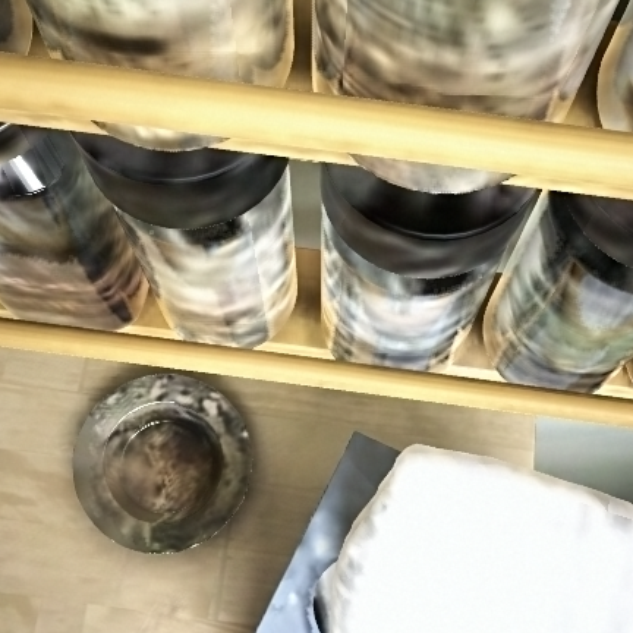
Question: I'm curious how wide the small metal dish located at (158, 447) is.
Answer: Roughly 86 millimetres.

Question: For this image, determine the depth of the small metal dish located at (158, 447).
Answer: Roughly 482 millimetres.

